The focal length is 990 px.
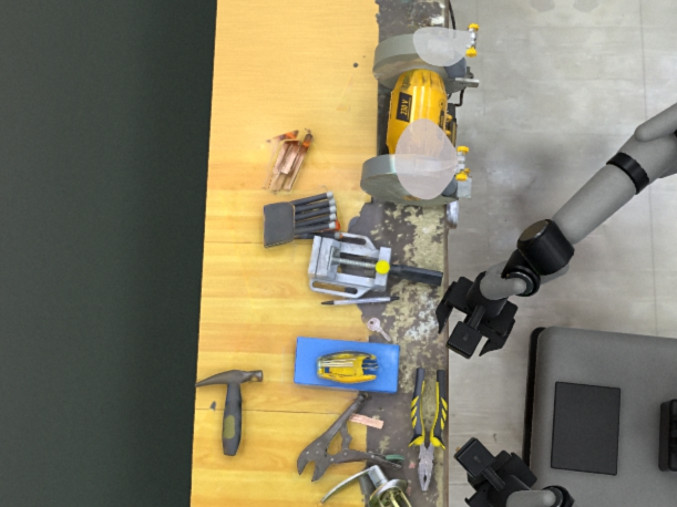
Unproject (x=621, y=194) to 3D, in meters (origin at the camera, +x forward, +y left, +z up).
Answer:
(1.404, -0.397, 0.083)

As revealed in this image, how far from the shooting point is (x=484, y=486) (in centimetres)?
143.5

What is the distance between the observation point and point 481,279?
150.3cm

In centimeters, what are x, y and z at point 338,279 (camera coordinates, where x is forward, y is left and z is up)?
(171.0, 0.0, -4.5)

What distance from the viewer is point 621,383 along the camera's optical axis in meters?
2.31

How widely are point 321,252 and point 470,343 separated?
1.147 ft

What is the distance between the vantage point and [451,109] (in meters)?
1.77

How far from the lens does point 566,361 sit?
7.626ft

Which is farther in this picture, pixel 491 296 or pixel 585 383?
pixel 585 383

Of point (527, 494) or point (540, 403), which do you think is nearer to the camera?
point (527, 494)

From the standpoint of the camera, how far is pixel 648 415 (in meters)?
2.29

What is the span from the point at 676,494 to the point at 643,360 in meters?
0.31

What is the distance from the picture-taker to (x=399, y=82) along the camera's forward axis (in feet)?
5.53

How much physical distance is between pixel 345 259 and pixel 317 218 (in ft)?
0.29

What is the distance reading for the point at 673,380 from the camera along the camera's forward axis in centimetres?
231.0

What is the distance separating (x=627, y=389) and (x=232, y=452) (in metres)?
1.08

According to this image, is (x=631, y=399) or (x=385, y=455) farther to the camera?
(x=631, y=399)
